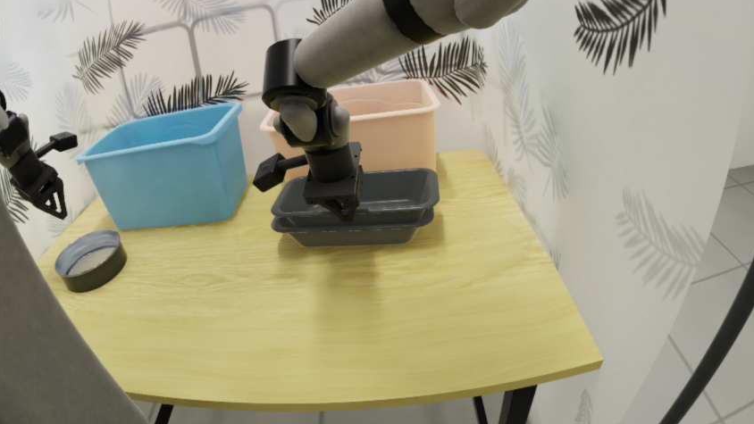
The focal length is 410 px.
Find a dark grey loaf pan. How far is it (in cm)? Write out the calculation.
Pixel: (333, 233)
Endpoints: (286, 233), (426, 225)
Size in the image = sqrt((426 - 286)^2 + (233 - 225)^2) = 140 px
True size ≈ 21.6 cm
Depth = focal length * true size / size in the image = 410 * 21.6 / 140 = 63.3 cm
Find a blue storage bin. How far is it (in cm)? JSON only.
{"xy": [149, 182], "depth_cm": 68.9}
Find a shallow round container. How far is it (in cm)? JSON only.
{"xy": [100, 253], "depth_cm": 66.7}
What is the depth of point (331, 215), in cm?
59.3
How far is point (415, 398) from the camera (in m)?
0.386
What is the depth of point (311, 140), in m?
0.426
